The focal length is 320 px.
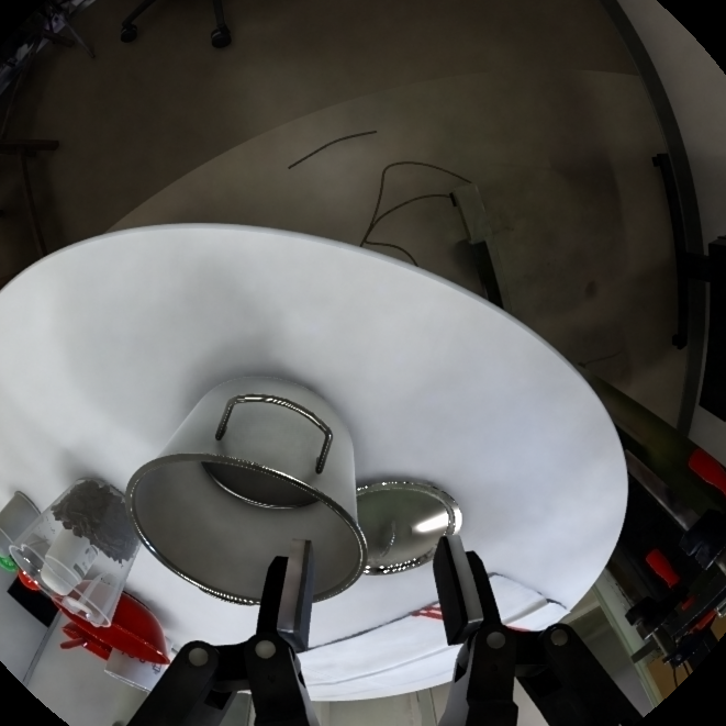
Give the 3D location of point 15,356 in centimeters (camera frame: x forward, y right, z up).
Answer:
(13.0, -24.2, 0.2)

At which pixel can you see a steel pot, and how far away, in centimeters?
(222, 461), 8.3 centimeters

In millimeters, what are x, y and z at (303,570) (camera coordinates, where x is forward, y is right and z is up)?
(85, -18, -65)

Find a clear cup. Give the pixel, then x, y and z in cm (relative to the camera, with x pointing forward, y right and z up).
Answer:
(102,546), at (12.9, -15.8, -11.5)

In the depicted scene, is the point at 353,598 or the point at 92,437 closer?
the point at 92,437

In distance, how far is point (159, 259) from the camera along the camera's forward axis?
12.3 centimetres

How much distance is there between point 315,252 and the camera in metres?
0.128

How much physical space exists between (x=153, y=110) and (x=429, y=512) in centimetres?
116.2

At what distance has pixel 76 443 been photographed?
0.511 feet

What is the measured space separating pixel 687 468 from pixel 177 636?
2.356 ft

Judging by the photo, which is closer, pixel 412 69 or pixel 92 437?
pixel 92 437

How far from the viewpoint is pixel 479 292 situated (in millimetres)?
881

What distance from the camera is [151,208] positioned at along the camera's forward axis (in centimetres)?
72.0

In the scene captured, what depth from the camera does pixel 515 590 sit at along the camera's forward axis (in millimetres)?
246

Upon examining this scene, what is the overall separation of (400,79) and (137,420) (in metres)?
0.986

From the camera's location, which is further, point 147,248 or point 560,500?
point 560,500

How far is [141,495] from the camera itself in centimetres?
9.8

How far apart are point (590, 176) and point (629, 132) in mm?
356

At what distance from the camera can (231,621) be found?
0.802 ft
